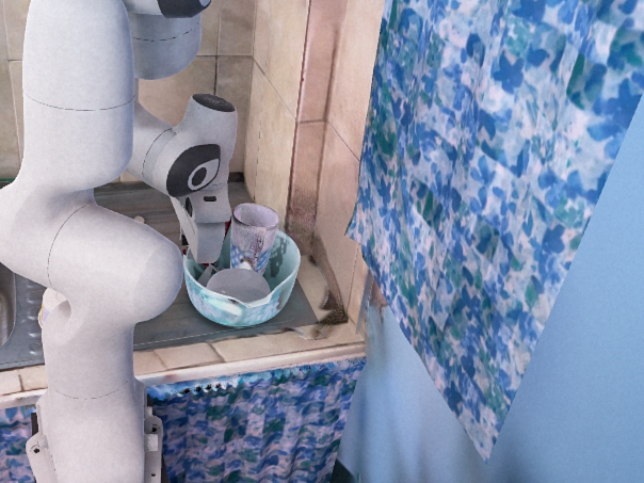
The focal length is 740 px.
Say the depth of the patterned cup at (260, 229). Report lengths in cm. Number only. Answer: 129.8
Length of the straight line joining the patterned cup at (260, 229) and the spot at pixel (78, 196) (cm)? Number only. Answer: 50.4
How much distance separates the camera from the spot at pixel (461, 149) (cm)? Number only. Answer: 84.0
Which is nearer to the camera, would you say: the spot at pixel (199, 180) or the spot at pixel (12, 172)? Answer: spot at pixel (199, 180)
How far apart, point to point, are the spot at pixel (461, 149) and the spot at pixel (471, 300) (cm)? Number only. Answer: 17.2
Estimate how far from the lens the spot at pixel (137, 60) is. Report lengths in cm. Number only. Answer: 90.2
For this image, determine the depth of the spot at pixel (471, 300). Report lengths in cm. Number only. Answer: 85.4
